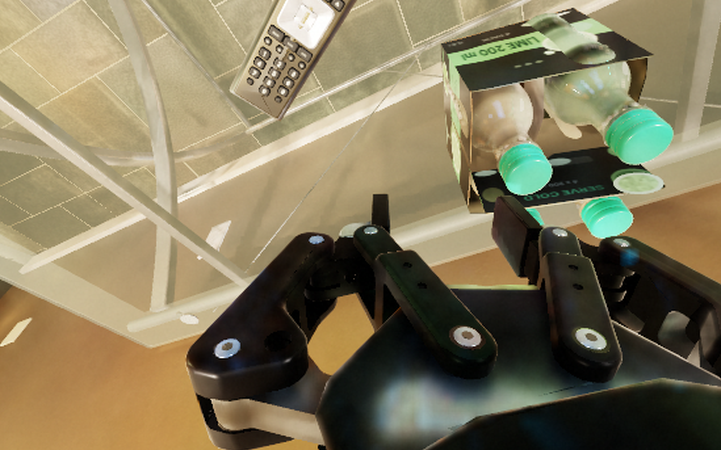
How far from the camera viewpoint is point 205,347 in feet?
0.240

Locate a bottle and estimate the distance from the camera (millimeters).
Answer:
(590, 99), 198 millimeters

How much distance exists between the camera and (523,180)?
0.187 m

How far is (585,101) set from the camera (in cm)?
20.1

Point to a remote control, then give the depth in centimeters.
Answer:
[281, 50], 27.8 centimeters

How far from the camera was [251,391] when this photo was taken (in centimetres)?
7.1

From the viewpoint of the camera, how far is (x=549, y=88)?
0.730 feet

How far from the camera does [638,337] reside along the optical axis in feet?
0.243

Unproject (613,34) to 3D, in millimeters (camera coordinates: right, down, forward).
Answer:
(172, -129, 218)

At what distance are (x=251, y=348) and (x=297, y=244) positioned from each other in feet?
0.142

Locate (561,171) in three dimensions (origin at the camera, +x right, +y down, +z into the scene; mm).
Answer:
(136, -36, 221)

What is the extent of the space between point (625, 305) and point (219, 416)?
0.426 feet

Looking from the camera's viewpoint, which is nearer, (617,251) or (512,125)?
(617,251)

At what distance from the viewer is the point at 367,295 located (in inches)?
4.83

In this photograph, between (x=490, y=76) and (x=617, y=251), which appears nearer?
(x=617, y=251)

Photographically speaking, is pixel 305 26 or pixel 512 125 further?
pixel 305 26

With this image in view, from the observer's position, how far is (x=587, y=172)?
215 mm

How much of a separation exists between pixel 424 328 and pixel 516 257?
0.080 meters

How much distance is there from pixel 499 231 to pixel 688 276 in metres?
0.070
